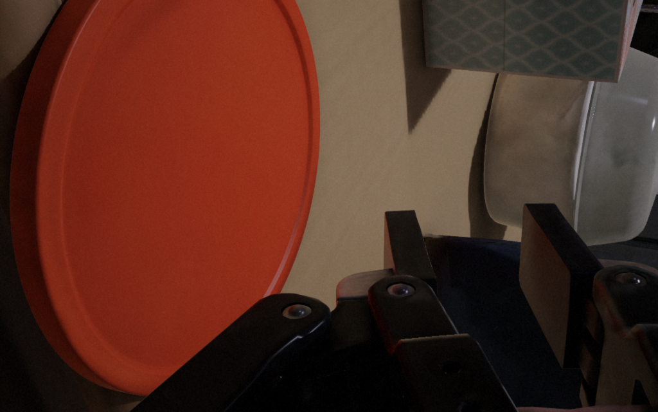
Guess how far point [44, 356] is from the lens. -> 280 millimeters, roughly.
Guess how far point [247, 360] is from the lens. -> 104 millimeters, roughly.
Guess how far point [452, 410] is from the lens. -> 85 millimeters, roughly.
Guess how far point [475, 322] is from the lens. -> 497 millimeters, roughly.
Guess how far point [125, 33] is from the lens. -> 196 millimeters, roughly.
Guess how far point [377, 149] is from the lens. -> 406 millimeters, roughly.
